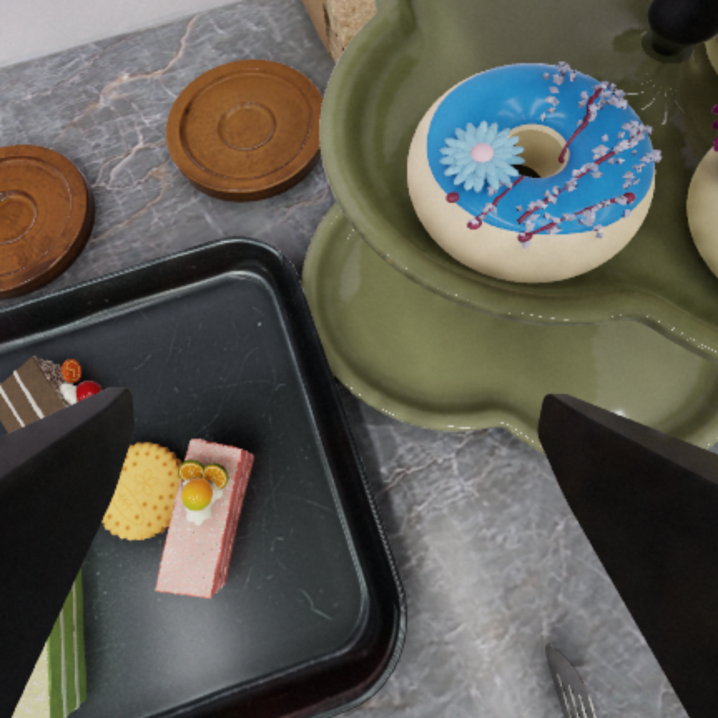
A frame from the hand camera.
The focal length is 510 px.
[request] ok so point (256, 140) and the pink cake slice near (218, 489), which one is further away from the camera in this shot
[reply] point (256, 140)
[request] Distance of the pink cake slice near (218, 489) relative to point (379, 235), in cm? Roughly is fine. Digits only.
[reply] 15
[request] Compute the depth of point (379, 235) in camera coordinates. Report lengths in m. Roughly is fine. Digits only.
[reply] 0.15
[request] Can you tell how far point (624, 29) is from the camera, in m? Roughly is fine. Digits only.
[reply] 0.19
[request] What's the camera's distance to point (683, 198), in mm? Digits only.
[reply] 171
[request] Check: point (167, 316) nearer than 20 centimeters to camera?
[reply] no
